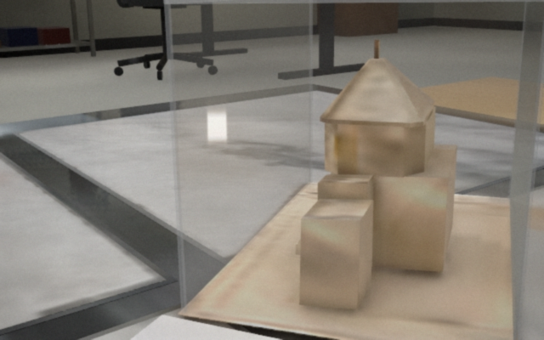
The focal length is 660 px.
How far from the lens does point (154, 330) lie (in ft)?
1.067

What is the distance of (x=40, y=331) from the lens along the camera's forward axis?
37.5 centimetres

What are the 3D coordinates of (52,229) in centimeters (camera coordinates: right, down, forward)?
(-17.7, 4.8, 52.8)

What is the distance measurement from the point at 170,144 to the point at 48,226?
28.4 centimetres

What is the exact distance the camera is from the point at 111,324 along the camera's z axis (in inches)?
15.00

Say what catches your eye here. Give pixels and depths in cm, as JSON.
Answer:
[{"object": "house model", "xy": [311, 334], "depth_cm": 35.9}]

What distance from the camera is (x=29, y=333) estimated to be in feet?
1.220

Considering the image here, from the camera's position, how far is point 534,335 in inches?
14.26

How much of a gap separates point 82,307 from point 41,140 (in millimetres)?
476

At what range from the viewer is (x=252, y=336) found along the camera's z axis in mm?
319

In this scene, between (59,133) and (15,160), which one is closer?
(15,160)

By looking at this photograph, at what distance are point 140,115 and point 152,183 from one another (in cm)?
35.6

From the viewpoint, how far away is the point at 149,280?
435 mm

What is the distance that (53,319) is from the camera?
0.388 metres

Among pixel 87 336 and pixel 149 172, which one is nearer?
pixel 87 336

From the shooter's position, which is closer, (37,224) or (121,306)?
(121,306)

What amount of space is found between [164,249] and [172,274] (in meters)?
0.045

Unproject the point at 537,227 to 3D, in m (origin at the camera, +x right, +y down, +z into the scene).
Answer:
(0.210, 0.045, 0.519)
